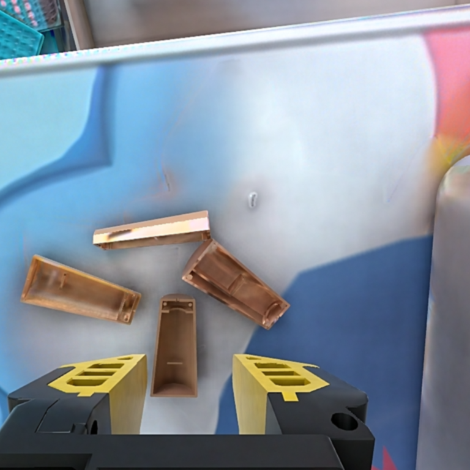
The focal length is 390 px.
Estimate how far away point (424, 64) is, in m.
0.159
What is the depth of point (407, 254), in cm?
17.9
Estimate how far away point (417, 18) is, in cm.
15.4
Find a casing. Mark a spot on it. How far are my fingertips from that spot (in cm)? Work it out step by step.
Where the fingertips would meet: at (189, 368), depth ≈ 16.3 cm
Casing: at (172, 382), depth ≈ 18.8 cm
Forward = object depth - fingertip depth = 18.8 - 16.3 = 2.5 cm
Right of the fingertips ≈ -0.9 cm
Down from the fingertips ≈ 1.6 cm
Total distance = sqrt(forward^2 + right^2 + down^2) = sqrt(2.5^2 + (-0.9)^2 + 1.6^2) = 3.1 cm
